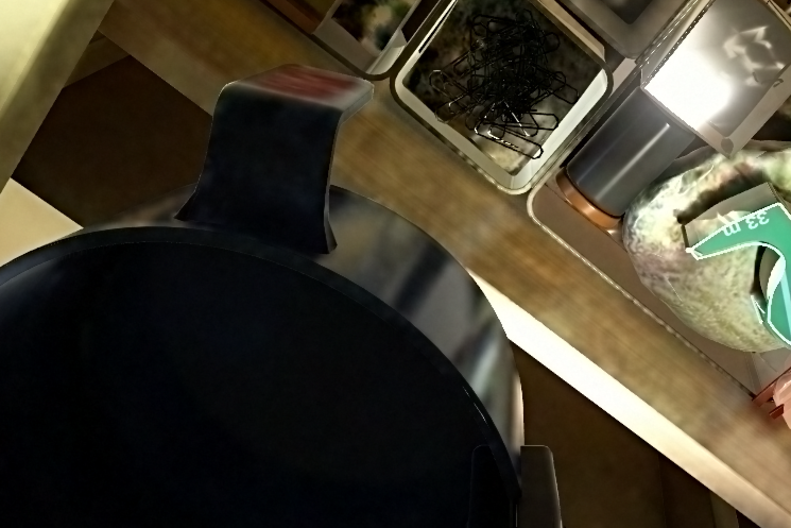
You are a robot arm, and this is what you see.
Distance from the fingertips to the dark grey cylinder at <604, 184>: 0.245 m.
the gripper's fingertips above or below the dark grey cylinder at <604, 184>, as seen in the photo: Below.
